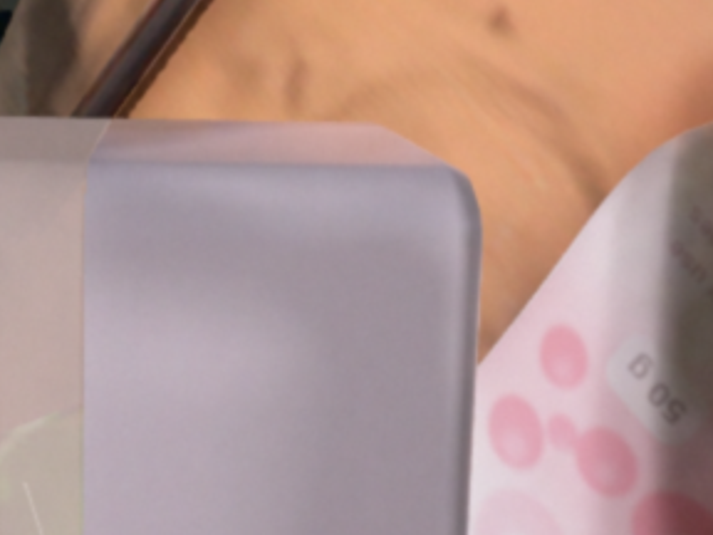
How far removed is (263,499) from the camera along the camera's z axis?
82 mm

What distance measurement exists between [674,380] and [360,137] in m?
0.098

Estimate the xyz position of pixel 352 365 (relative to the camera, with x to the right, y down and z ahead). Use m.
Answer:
(0.000, 0.006, 0.081)

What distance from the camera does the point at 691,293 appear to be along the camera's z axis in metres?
0.181

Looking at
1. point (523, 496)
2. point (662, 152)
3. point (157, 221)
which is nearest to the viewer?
point (157, 221)

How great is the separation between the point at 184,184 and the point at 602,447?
127mm

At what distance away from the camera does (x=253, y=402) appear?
0.081 meters

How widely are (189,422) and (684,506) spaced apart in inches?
4.86

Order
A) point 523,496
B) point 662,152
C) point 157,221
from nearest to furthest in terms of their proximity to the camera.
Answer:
point 157,221, point 662,152, point 523,496

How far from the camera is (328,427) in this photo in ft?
0.267

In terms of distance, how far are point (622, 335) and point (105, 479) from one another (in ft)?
0.395

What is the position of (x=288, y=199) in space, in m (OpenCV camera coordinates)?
(-0.004, -0.004, 0.080)

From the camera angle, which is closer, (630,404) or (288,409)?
(288,409)

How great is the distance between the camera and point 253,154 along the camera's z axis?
0.282 ft

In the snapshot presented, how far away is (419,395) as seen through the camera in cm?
8.2

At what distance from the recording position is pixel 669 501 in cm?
19.0

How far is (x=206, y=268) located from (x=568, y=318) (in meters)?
0.124

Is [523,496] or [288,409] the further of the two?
[523,496]

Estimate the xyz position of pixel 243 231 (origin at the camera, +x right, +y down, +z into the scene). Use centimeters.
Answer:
(-0.7, -0.2, 7.9)

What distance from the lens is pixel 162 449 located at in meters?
0.080

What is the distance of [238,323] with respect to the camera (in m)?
0.080
